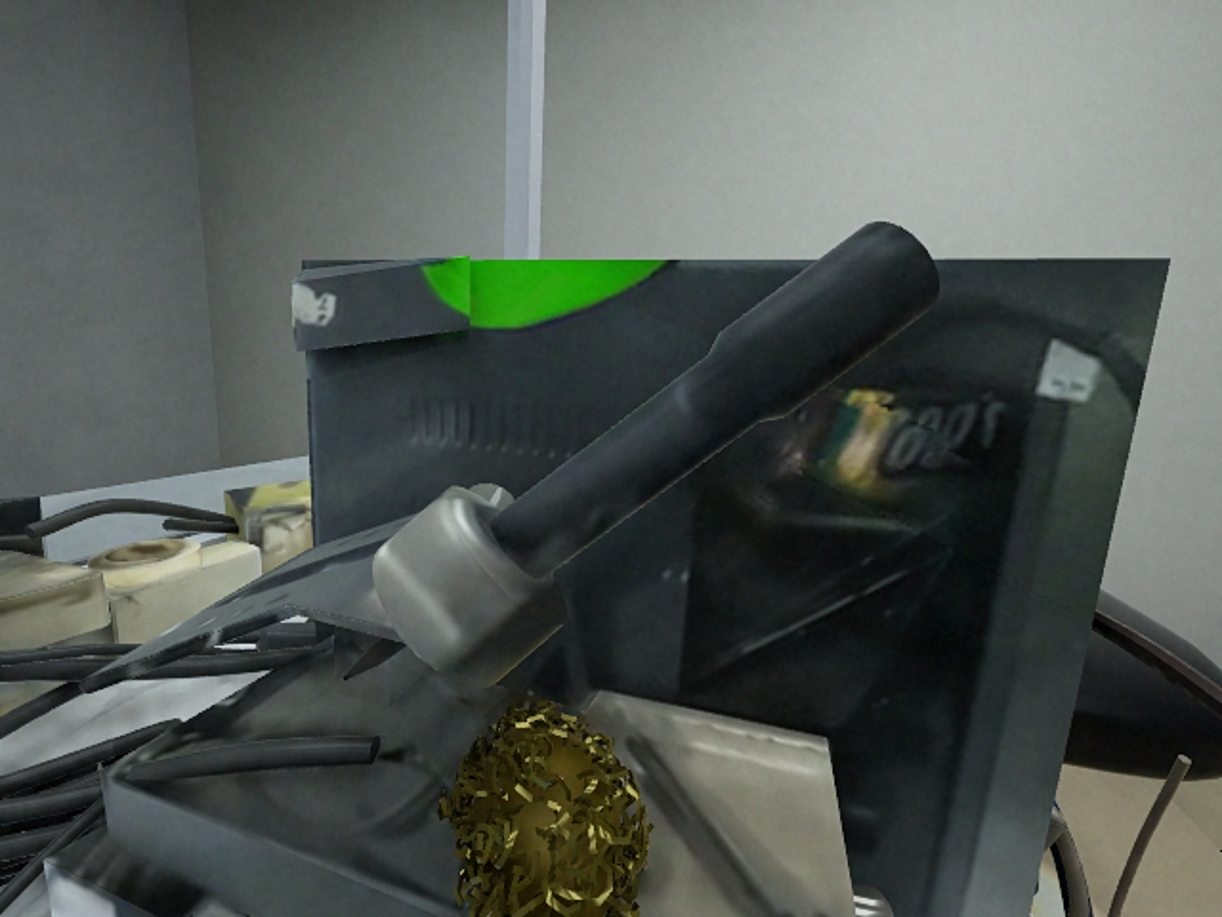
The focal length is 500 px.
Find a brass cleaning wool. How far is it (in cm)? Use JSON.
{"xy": [568, 833], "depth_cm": 8.0}
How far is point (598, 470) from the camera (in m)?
0.082
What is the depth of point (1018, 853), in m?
0.130
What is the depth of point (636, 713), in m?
0.143
